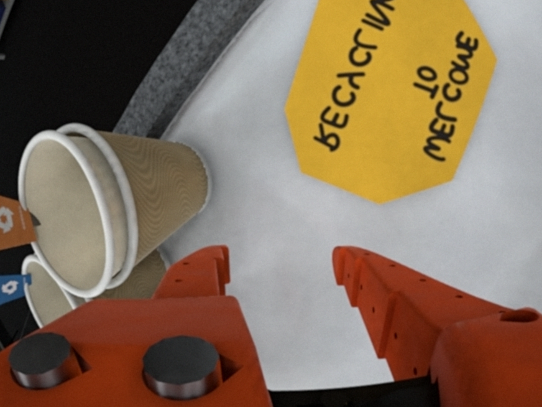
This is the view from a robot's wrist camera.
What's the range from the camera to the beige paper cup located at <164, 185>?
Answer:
0.151 meters.
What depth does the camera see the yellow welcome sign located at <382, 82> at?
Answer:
That's 0.153 meters.
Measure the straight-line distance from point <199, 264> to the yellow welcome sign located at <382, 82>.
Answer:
0.135 meters
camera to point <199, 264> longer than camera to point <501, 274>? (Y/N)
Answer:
N.
